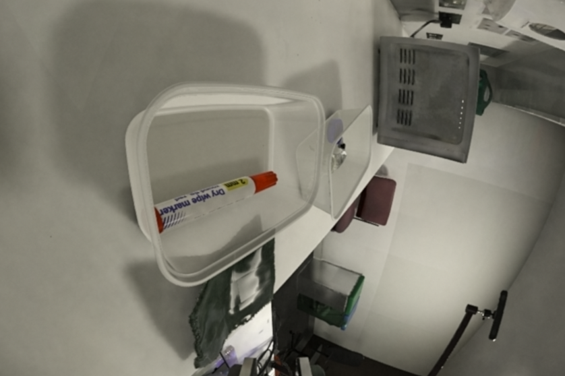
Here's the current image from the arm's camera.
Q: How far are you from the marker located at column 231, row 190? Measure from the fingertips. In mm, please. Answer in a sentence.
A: The distance from the fingertips to the marker located at column 231, row 190 is 132 mm.
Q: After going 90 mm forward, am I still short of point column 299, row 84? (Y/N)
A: Y.
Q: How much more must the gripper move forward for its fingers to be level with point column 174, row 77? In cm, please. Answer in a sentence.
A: To be level with point column 174, row 77, the gripper must still advance 0.6 cm.
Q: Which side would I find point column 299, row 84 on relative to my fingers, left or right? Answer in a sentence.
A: The lateral correction needed for point column 299, row 84 is to the right.
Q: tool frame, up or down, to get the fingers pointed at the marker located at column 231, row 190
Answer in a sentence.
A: In gripper coordinates, pointing straight at the marker located at column 231, row 190 requires the gripper to move up.
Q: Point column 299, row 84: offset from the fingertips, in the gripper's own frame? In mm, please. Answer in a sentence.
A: In gripper coordinates, the offset from the fingertips to point column 299, row 84 is 24 mm right, 244 mm up and 123 mm forward.
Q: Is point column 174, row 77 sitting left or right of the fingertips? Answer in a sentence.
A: Relative to the end effector, point column 174, row 77 falls on the left.
